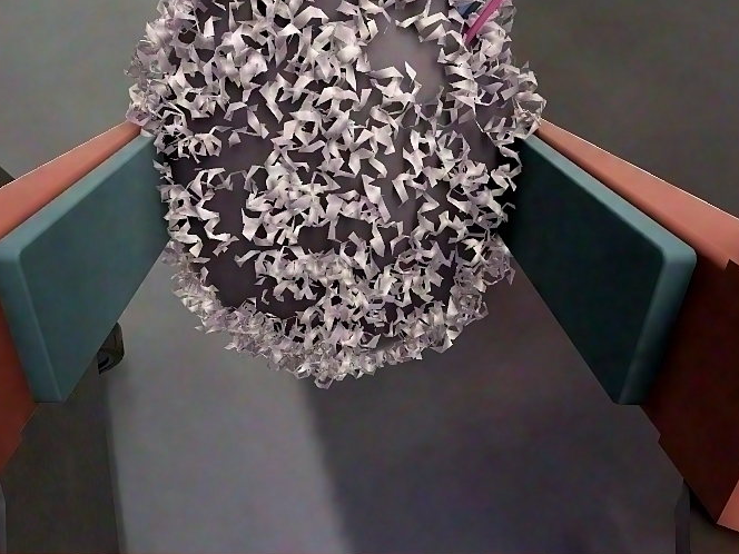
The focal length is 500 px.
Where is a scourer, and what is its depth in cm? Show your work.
Position in the image: (381, 108)
Edge pixels: (159, 180), (528, 64)
Apparent size = √((528 - 159)² + (180 - 64)²) = 387 px
Physical size ≈ 6.5 cm
Distance = focal length × physical size / apparent size = 500 × 6.5 / 387 = 8.4 cm
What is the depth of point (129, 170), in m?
0.074
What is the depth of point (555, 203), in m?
0.070
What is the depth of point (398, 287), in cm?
8.9
